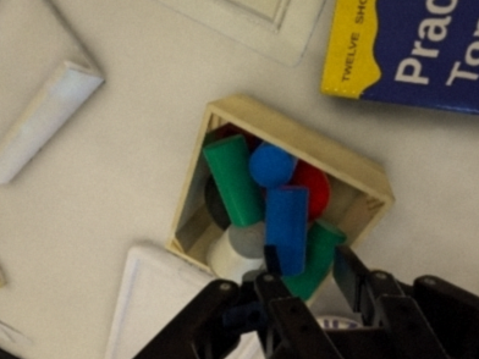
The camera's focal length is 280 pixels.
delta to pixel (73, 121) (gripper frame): Left 20.6 cm, up 8.0 cm, forward 15.4 cm
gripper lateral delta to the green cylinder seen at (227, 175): Left 4.6 cm
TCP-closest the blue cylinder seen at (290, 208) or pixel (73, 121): The blue cylinder seen at (290, 208)
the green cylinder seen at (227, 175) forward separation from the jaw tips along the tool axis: 3.4 cm
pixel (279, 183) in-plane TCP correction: Left 1.2 cm, up 3.9 cm
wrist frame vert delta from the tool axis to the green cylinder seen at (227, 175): Up 4.5 cm
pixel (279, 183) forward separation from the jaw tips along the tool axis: 3.2 cm
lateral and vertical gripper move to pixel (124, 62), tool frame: Left 13.7 cm, up 12.8 cm
